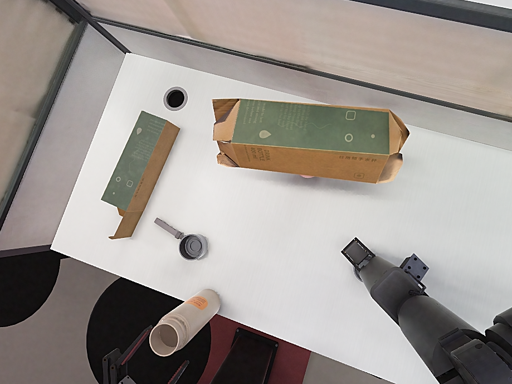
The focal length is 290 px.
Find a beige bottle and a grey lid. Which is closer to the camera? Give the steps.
Beige bottle: at (169, 332), depth ≈ 50.0 cm
Grey lid: at (193, 243), depth ≈ 63.8 cm
Comparison: 50.0 < 63.8
Answer: beige bottle
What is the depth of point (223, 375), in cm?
95.3
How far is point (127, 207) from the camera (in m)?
0.603
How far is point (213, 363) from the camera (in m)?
1.275
